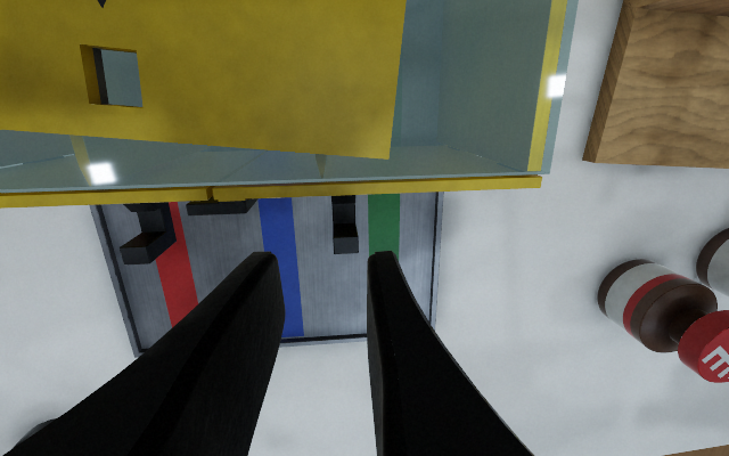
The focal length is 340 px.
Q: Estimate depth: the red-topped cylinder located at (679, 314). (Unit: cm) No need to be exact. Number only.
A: 17
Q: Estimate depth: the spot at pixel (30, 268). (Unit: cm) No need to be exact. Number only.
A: 17
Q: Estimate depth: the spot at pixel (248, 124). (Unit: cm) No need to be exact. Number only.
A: 7
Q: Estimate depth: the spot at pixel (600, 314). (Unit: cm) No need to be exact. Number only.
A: 21
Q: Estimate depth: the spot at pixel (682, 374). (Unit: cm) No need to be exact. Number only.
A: 24
